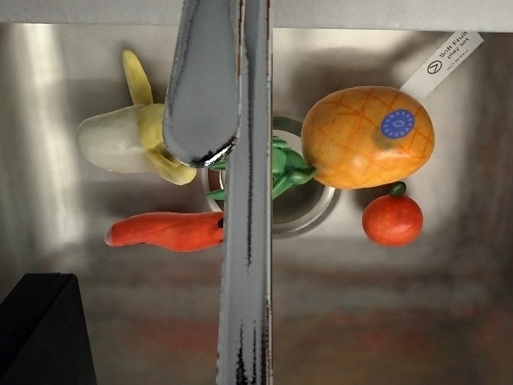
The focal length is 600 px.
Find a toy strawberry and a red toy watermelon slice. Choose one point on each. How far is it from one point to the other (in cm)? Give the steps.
Toy strawberry: pixel (380, 222), depth: about 48.9 cm
Red toy watermelon slice: pixel (169, 228), depth: about 48.2 cm
Offset in the image plane: about 17.0 cm
Depth offset = 48.9 - 48.2 = 0.7 cm
Total distance = sqrt(offset in the image plane^2 + depth offset^2) = sqrt(17.0^2 + 0.7^2) = 17.0 cm
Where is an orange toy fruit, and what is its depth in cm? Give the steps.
Position in the image: (345, 154)
Edge pixels: (361, 86), (406, 176)
Size in pixels = sqrt((406 - 361)^2 + (176 - 86)^2) = 101 px
True size: about 7.5 cm
Distance from the camera = focal length * true size / size in pixels = 600 * 7.5 / 101 = 44.6 cm
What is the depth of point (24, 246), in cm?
49.4
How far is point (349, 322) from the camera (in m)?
0.53
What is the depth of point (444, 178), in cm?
52.8
